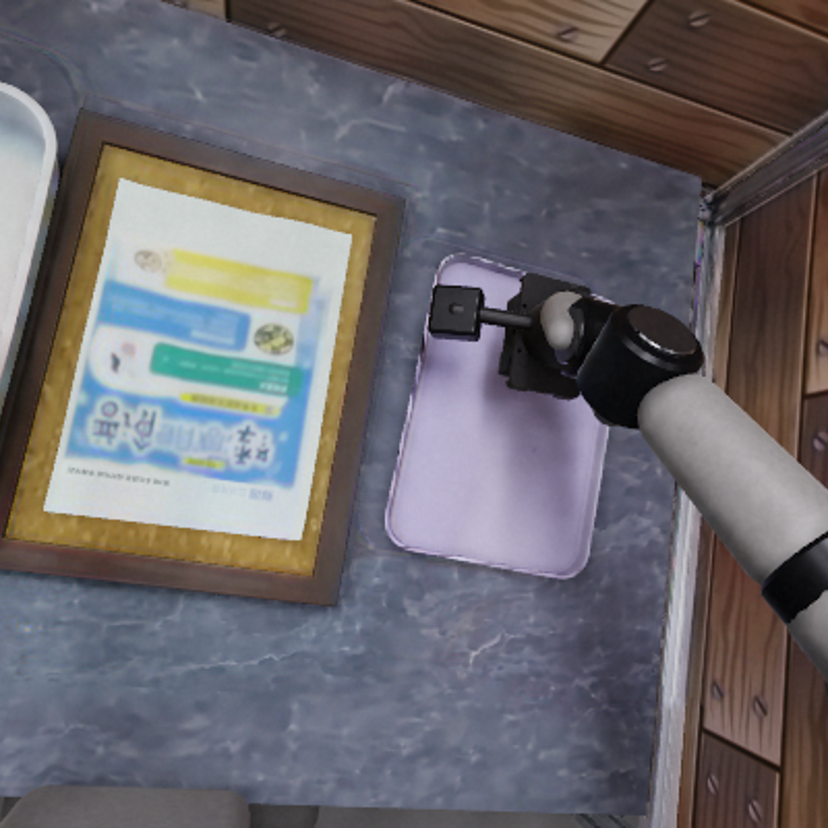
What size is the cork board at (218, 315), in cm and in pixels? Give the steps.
Actual size ≈ 40.2 cm
Endpoints: (147, 585), (260, 157)
Size in the image = √((260 - 147)² + (585 - 157)²) = 443 px
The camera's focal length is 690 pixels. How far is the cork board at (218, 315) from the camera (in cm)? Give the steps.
Distance from the camera = focal length × actual size / size in the image = 690 × 40.2 / 443 = 62.6 cm
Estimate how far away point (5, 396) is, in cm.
56.3
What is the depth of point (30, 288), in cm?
56.7
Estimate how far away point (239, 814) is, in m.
0.517
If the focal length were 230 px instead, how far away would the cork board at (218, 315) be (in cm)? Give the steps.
Distance from the camera = focal length × actual size / size in the image = 230 × 40.2 / 443 = 20.9 cm
